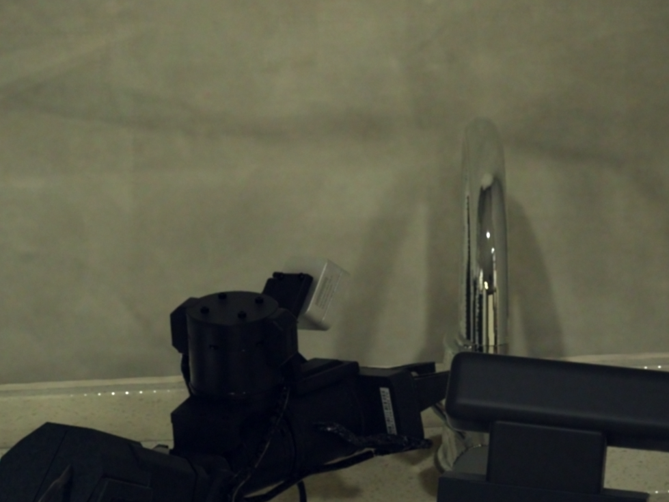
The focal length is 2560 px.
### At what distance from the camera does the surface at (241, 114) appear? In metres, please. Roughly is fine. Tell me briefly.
About 1.7 meters.

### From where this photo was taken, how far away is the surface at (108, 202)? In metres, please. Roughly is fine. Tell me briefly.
Estimated at 1.8 meters.

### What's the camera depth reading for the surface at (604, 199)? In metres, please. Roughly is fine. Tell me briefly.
It's about 1.8 meters away.

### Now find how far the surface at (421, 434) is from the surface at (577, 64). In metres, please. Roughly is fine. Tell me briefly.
Roughly 0.3 meters in a straight line.

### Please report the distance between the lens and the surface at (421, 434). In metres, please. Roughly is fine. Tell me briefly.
Close to 1.6 meters.

